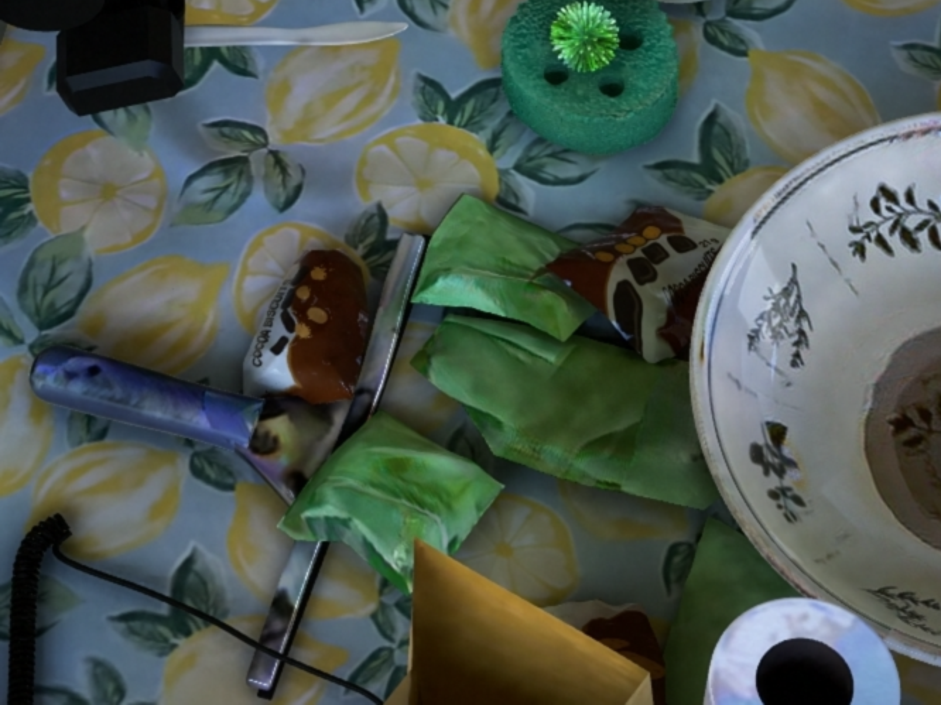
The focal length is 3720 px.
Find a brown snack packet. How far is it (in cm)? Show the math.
Pixel: (310, 356)
Edges: (296, 395), (321, 248)
Apparent size = sqrt((321 - 296)^2 + (395 - 248)^2) = 149 px
Real size ≈ 8.3 cm
Distance = focal length * real size / apparent size = 3720 * 8.3 / 149 = 207.2 cm
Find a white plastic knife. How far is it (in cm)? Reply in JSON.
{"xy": [247, 37], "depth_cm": 198.3}
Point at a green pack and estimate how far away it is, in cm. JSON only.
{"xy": [397, 486], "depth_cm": 189.6}
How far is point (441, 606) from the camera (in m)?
1.649
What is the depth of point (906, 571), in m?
1.908
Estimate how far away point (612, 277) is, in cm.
196.4
